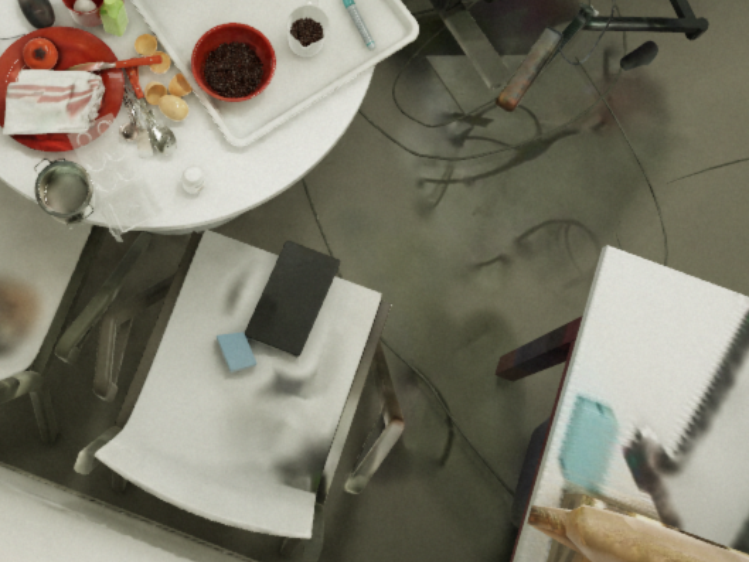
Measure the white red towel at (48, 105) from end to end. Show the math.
Actual size ≈ 16.3 cm
Edge pixels: (5, 105), (93, 105)
Size in the image = 93 − 5 = 88 px
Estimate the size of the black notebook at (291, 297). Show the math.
Actual size ≈ 22.7 cm
Edge pixels: (270, 347), (313, 249)
Size in the image = √((313 − 270)² + (347 − 249)²) = 107 px
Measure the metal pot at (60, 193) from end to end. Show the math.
Actual size ≈ 10.6 cm
Edge pixels: (33, 189), (93, 189)
Size in the image = 93 − 33 = 60 px
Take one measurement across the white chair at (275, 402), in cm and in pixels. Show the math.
Actual size ≈ 61.8 cm
Edge pixels: (99, 334), (391, 447)
Size in the image = √((391 − 99)² + (447 − 334)²) = 313 px
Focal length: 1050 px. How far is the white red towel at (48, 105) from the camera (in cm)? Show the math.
Depth = focal length × actual size / size in the image = 1050 × 16.3 / 88 = 194.5 cm
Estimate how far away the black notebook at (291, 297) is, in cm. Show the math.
Depth = focal length × actual size / size in the image = 1050 × 22.7 / 107 = 222.8 cm
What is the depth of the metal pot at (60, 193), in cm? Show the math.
Depth = focal length × actual size / size in the image = 1050 × 10.6 / 60 = 185.5 cm
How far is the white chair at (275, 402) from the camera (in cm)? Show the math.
Depth = focal length × actual size / size in the image = 1050 × 61.8 / 313 = 207.3 cm
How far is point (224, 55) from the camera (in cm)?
205.3
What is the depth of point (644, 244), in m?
2.774
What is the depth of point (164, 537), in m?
2.218
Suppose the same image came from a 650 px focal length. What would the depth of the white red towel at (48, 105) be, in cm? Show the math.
Depth = focal length × actual size / size in the image = 650 × 16.3 / 88 = 120.4 cm
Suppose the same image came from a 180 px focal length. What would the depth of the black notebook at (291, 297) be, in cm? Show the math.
Depth = focal length × actual size / size in the image = 180 × 22.7 / 107 = 38.2 cm
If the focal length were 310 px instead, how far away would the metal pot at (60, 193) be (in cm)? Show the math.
Depth = focal length × actual size / size in the image = 310 × 10.6 / 60 = 54.8 cm
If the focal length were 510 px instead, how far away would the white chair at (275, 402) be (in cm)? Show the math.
Depth = focal length × actual size / size in the image = 510 × 61.8 / 313 = 100.7 cm
